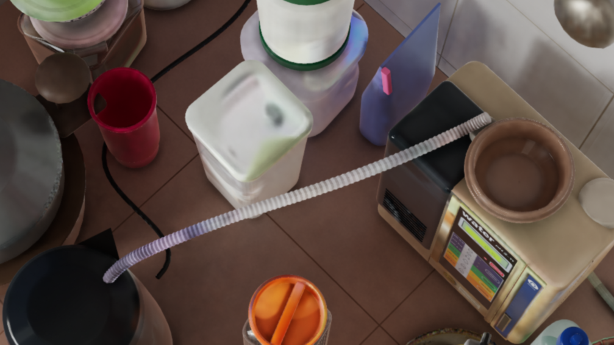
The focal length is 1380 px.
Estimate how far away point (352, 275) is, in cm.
161.2
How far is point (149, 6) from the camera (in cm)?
172.8
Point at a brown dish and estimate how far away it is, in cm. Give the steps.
Position in the image: (538, 182)
Endpoints: (464, 170), (574, 170)
Size in pixels = 574 - 464 = 110 px
True size: about 10.5 cm
Distance from the camera = focal length * true size / size in pixels = 1380 * 10.5 / 110 = 131.7 cm
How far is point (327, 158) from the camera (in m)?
1.668
